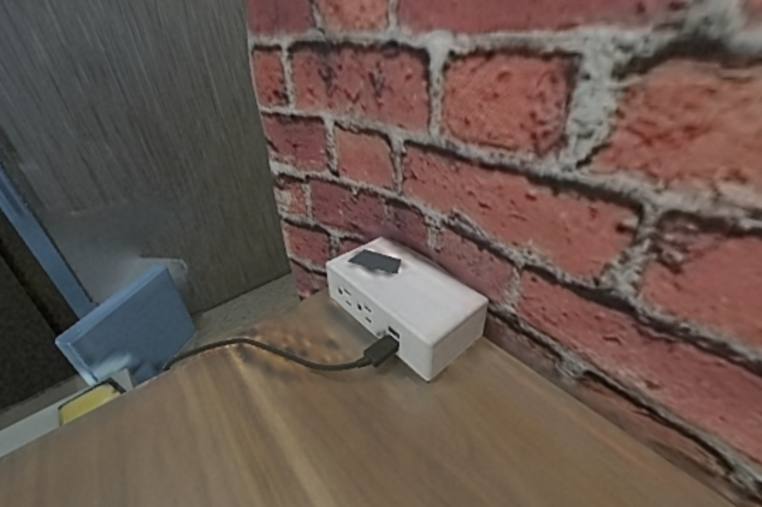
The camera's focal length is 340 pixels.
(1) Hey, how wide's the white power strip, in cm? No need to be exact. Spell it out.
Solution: eight centimetres
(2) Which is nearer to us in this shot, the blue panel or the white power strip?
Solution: the white power strip
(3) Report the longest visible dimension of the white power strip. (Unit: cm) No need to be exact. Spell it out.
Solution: fourteen centimetres
